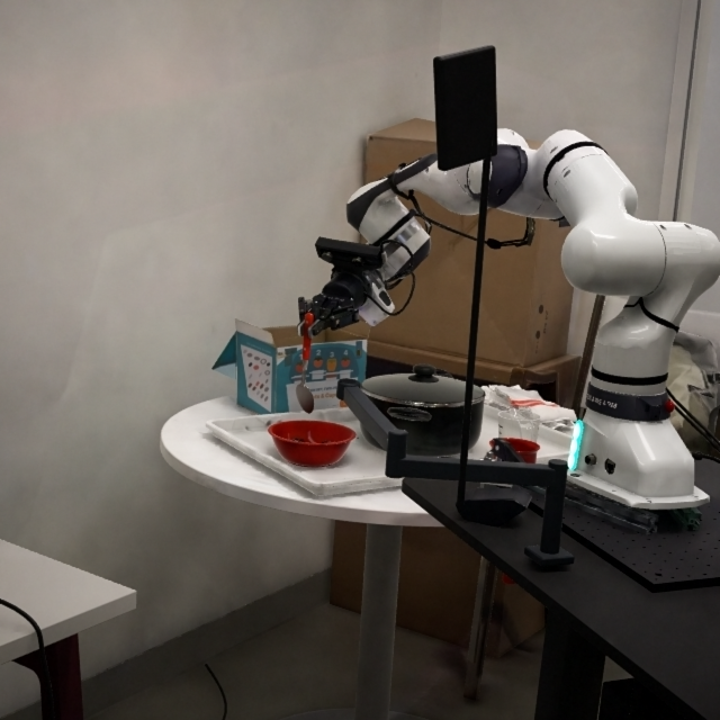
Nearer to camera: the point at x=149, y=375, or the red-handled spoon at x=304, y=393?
The red-handled spoon at x=304, y=393
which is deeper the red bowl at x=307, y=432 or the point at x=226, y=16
The point at x=226, y=16
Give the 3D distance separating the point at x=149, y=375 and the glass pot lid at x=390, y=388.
0.69 m
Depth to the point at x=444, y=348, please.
3.46 m
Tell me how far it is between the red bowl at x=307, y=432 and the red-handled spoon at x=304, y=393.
0.13 m
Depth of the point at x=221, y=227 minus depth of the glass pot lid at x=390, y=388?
0.56 m
